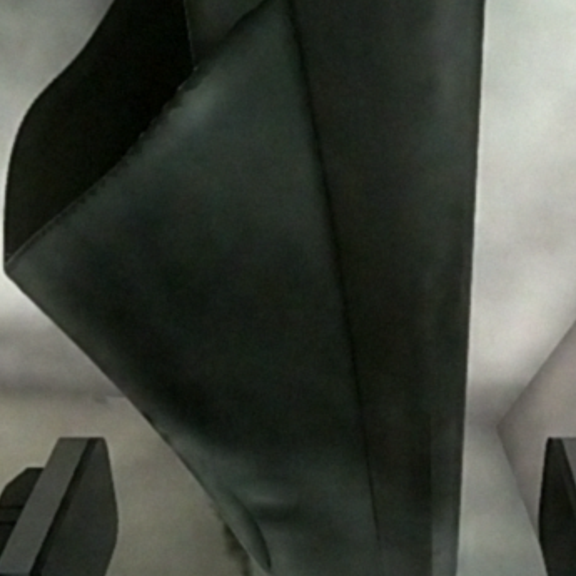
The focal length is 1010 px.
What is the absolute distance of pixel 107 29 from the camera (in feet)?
0.59

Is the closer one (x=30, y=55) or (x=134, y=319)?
(x=134, y=319)

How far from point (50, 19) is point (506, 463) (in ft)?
0.60

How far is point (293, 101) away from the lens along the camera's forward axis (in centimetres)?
11.3

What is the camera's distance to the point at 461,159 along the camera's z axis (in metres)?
0.11

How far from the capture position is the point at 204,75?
4.35 inches

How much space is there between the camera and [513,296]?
0.896 feet

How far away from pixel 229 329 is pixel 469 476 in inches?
7.14

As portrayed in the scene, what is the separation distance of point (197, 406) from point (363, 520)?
0.04 meters

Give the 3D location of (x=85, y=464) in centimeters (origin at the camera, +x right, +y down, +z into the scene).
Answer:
(-3.2, 2.8, 15.9)

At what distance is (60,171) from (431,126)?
0.238 feet

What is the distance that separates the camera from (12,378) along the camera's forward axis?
268 mm

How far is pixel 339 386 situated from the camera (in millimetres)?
139

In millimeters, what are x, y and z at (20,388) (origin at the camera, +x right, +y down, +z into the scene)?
(-70, 27, 271)

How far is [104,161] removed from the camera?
170 mm

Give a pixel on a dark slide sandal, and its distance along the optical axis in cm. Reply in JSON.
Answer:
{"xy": [308, 298], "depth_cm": 12.9}
